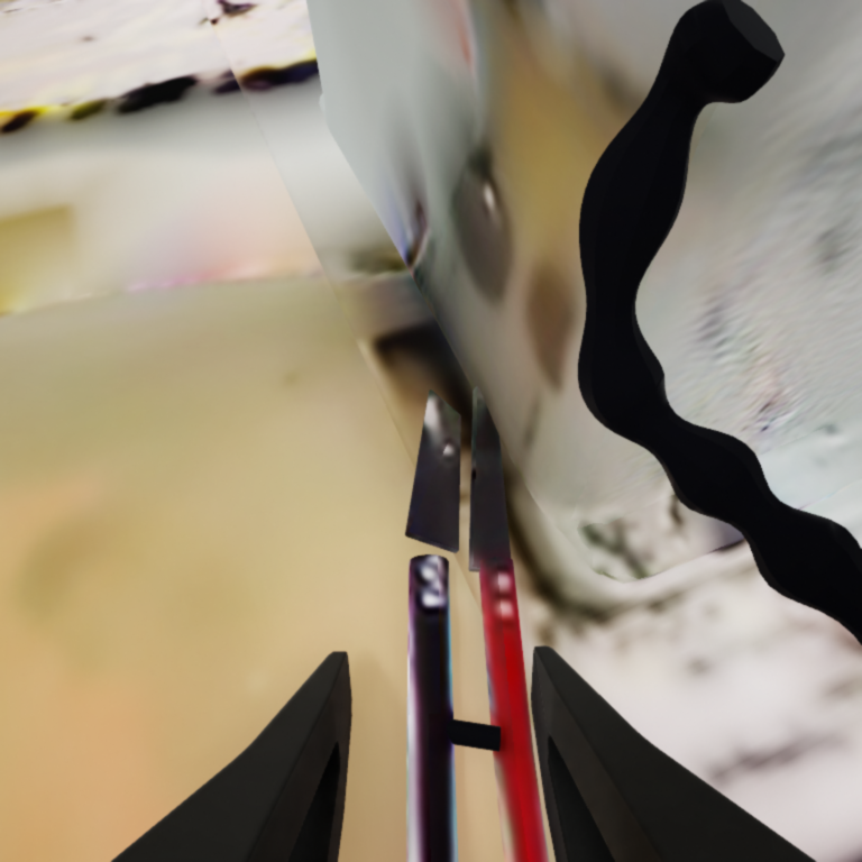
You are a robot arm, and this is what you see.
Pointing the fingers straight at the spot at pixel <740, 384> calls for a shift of 55 mm to the right and 52 mm up.
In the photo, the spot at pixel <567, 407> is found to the right of the gripper.
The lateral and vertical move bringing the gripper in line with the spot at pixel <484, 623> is 9 mm to the right and 5 mm up.
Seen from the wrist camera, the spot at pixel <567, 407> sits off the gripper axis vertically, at 47 mm up.
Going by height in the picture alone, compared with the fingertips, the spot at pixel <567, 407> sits higher.
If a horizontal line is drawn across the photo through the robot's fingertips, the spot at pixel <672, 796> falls below it.
